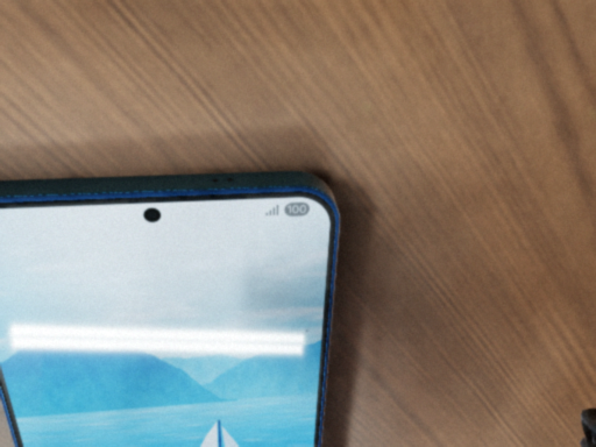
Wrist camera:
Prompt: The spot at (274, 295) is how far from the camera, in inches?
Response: 5.8 inches.

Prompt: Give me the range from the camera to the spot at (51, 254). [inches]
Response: 5.3 inches.

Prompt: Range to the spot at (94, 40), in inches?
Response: 4.8 inches.

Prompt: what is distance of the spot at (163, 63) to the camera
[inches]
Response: 5.0 inches.

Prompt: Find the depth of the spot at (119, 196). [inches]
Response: 5.1 inches.

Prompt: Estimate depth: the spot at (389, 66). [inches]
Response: 5.3 inches.

